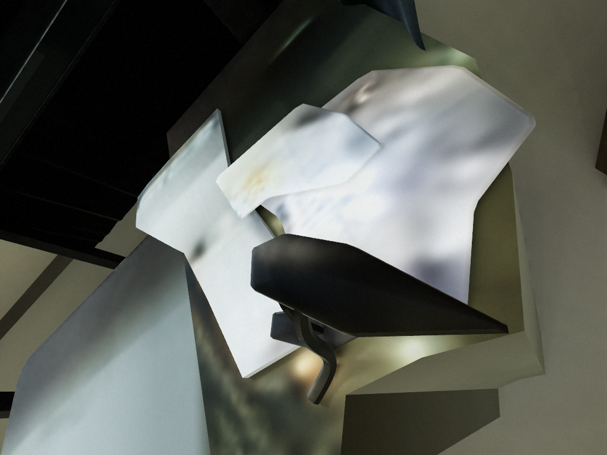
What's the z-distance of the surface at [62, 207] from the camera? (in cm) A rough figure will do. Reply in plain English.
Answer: Looking through the camera, the surface at [62, 207] is about 121 cm away.
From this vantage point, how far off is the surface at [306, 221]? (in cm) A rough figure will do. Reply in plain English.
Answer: The surface at [306, 221] appears at a camera distance of 20 cm.
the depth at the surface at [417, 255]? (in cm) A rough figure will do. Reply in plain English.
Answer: Judging by eye, the surface at [417, 255] is 15 cm from the camera.
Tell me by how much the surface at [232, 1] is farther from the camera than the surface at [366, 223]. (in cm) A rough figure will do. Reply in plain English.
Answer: Measured from the camera, the surface at [232, 1] sits behind the surface at [366, 223] by 20 cm.
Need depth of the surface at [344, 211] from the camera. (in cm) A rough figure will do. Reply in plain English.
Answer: In camera coordinates, the surface at [344, 211] has a depth of 18 cm.
